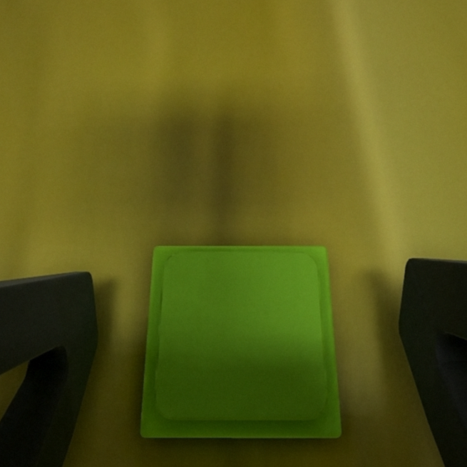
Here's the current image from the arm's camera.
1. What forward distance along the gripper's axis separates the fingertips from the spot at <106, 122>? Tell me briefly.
Approximately 1.8 inches.
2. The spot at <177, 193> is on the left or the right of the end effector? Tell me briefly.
Left!
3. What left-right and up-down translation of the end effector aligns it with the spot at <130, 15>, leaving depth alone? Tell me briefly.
1.3 inches to the left and 2.1 inches up, roughly.
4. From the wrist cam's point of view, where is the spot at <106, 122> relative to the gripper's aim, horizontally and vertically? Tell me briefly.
Slide 1.4 inches to the left and 1.0 inches up.
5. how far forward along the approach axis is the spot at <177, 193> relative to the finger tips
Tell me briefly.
1.3 inches from the fingertips.
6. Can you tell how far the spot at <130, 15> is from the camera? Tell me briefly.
Its depth is about 5.2 inches.
